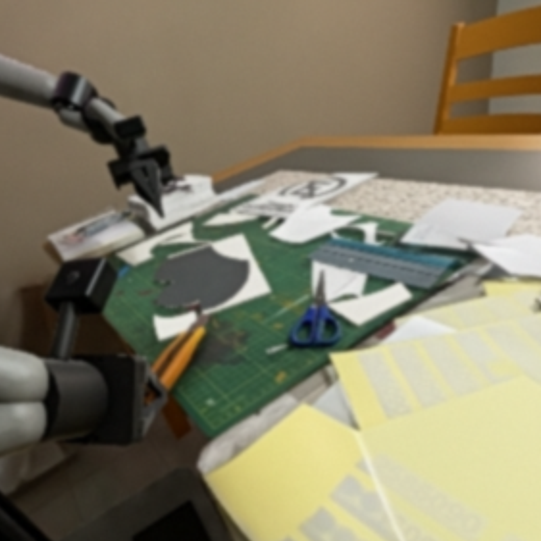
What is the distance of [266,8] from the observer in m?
1.451

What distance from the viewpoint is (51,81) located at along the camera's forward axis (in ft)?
2.362

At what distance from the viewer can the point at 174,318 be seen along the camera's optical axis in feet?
1.747

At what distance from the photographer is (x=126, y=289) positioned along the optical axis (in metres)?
0.662

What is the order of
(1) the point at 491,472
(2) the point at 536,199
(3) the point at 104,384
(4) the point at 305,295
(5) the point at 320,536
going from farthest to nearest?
(2) the point at 536,199 → (4) the point at 305,295 → (3) the point at 104,384 → (1) the point at 491,472 → (5) the point at 320,536

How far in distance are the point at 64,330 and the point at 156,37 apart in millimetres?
1204

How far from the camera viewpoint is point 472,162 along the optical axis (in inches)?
33.07

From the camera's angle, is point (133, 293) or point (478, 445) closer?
point (478, 445)

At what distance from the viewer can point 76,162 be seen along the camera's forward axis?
1.188m

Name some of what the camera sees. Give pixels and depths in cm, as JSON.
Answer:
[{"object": "green cutting mat", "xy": [220, 384], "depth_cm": 39.8}, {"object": "yellow sticker sheets", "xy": [376, 378], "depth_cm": 34.2}, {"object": "white card", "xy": [495, 222], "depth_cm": 53.1}, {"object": "curled white paper", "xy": [528, 262], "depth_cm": 44.7}]

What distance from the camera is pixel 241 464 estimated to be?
0.918 ft

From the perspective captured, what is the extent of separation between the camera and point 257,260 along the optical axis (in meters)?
0.648

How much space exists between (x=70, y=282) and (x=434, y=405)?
0.295 meters

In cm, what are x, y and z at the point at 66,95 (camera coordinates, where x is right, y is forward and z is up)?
(-33.5, 70.7, 27.3)

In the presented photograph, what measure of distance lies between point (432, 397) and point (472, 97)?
44.88 inches

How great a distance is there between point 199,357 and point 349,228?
0.342m

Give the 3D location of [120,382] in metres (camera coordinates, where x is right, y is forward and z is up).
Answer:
(-0.111, 0.281, -0.084)

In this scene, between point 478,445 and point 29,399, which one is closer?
point 29,399
